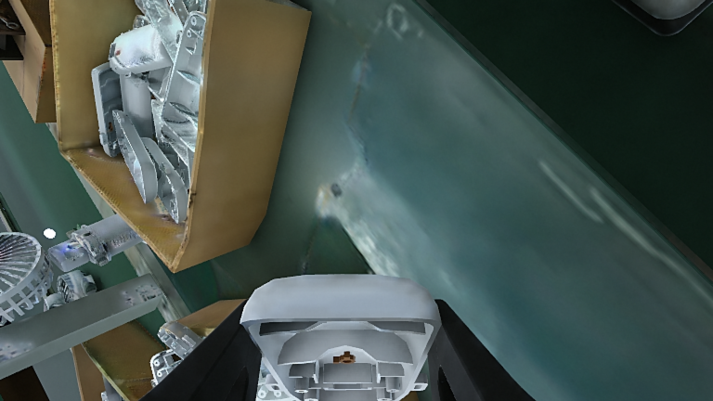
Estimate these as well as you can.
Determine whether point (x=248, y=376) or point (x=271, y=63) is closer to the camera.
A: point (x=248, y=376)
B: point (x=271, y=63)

A

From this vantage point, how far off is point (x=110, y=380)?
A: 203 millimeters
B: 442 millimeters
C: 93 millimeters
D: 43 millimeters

B

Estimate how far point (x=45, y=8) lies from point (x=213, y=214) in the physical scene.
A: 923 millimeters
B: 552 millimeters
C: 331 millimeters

C

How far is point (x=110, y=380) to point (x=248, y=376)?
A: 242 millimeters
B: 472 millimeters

B

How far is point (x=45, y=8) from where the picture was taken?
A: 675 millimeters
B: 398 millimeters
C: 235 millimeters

B

